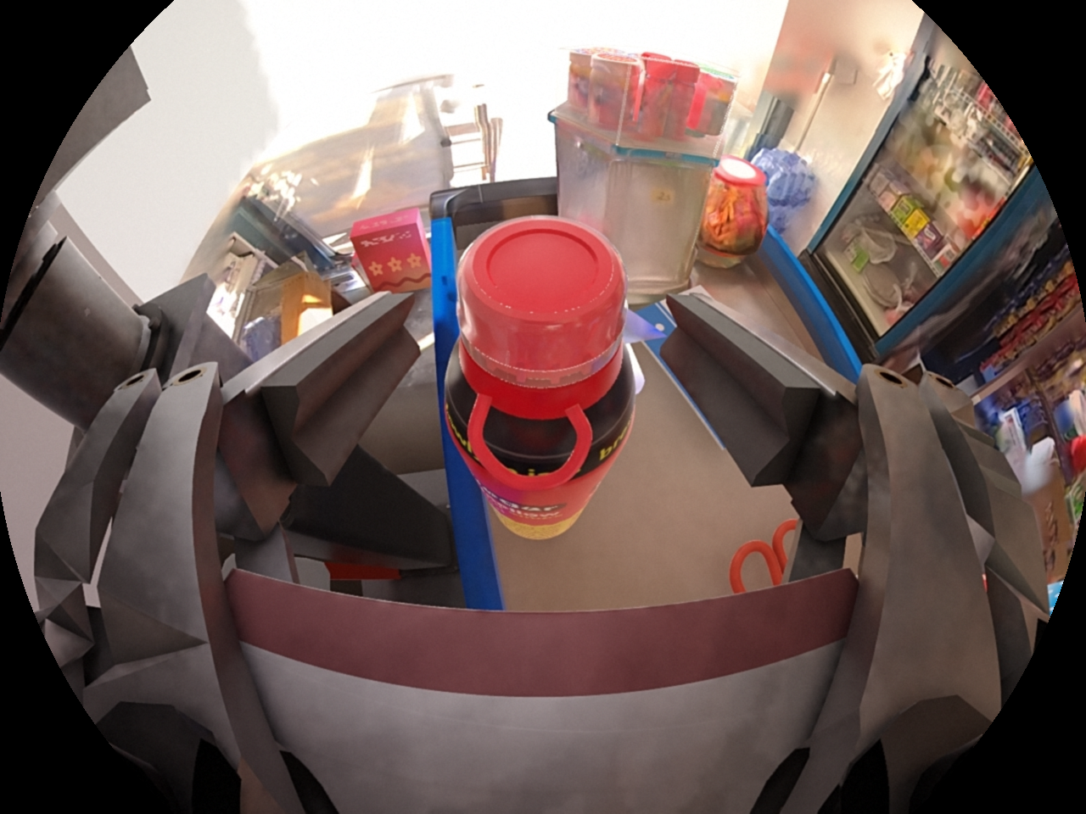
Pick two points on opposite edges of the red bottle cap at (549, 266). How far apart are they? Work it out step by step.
True size ~ 3.7 cm
Opposite edges: (472, 266), (612, 266)
Size in the image = 612 - 472 = 140 px
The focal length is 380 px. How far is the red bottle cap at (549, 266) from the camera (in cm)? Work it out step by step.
Distance = focal length * true size / size in the image = 380 * 3.7 / 140 = 10.0 cm
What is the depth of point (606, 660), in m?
0.016
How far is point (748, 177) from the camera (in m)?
0.401
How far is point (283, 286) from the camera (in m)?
1.130
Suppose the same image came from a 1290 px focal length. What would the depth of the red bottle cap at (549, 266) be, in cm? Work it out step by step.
Distance = focal length * true size / size in the image = 1290 * 3.7 / 140 = 34.1 cm
